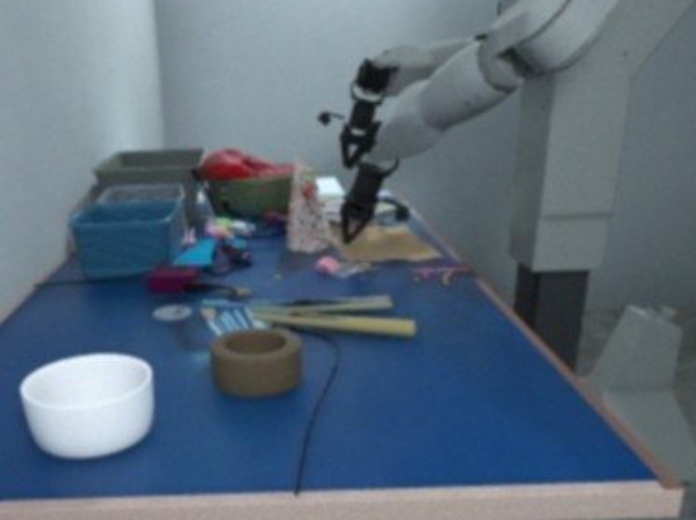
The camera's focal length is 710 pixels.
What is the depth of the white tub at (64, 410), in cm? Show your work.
Real size ≈ 13.4 cm
Edge pixels: (26, 419), (152, 393)
Size in the image = √((152 - 26)² + (419 - 393)²) = 129 px
Depth = focal length · real size / size in the image = 710 · 13.4 / 129 = 73.8 cm
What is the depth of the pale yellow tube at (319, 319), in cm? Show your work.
Real size ≈ 25.1 cm
Edge pixels: (252, 312), (415, 329)
Size in the image = √((415 - 252)² + (329 - 312)²) = 164 px
Depth = focal length · real size / size in the image = 710 · 25.1 / 164 = 108.7 cm
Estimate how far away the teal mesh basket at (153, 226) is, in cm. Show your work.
Real size ≈ 21.2 cm
Edge pixels: (74, 242), (178, 237)
Size in the image = √((178 - 74)² + (242 - 237)²) = 104 px
Depth = focal length · real size / size in the image = 710 · 21.2 / 104 = 144.7 cm
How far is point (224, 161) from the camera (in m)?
1.84
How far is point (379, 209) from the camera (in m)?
1.88
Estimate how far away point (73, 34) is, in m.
1.83
